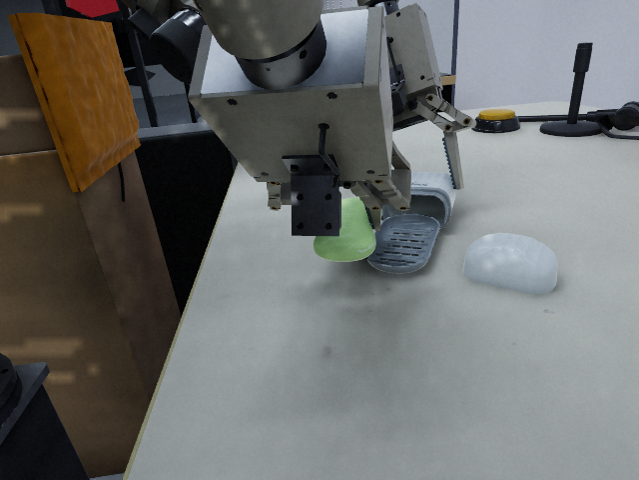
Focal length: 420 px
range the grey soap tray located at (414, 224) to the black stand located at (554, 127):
47 centimeters
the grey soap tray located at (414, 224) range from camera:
42 centimeters
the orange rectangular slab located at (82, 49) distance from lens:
65 centimeters
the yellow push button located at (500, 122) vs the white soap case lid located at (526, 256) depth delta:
45 centimeters
